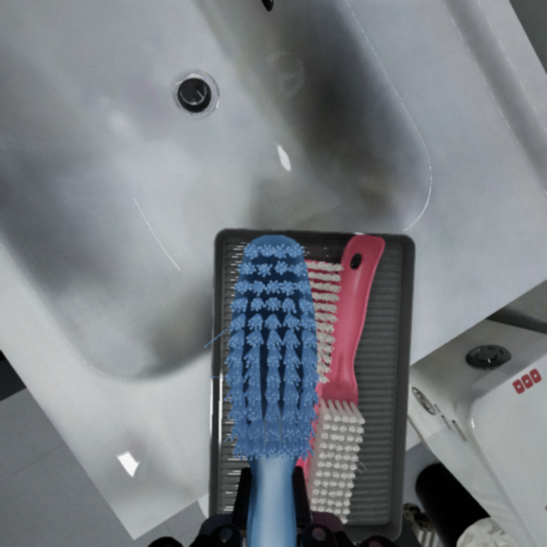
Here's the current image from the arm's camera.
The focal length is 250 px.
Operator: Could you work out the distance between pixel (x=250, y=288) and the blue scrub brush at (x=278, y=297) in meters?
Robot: Around 0.022 m.
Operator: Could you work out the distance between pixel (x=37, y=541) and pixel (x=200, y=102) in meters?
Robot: Around 1.740 m.
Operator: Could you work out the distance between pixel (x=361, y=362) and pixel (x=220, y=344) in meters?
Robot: Around 0.123 m.
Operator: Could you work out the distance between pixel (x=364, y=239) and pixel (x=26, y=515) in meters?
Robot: Around 1.707 m.
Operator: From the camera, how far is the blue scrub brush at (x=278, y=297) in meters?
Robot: Around 0.121 m.
